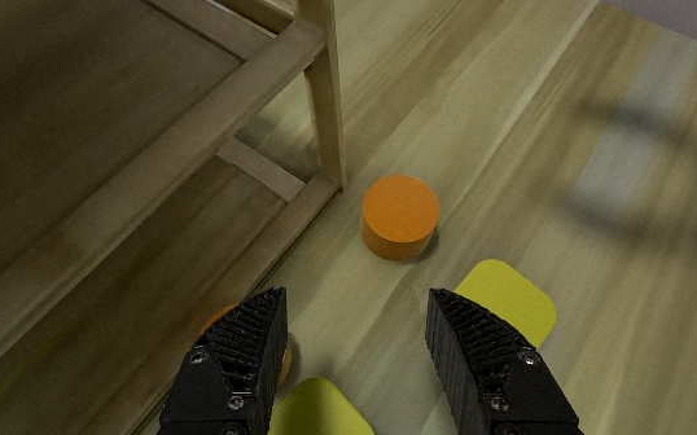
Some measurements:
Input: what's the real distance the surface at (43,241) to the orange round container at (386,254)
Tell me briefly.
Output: Roughly 201 mm.
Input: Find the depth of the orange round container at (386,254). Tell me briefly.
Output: Roughly 306 mm.
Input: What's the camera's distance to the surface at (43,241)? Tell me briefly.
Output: Its depth is about 163 mm.
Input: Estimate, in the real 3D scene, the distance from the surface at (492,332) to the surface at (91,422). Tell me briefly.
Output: Around 235 mm, point to point.
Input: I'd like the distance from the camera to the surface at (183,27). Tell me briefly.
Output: About 220 mm from the camera.
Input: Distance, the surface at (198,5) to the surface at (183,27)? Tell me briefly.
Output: approx 16 mm
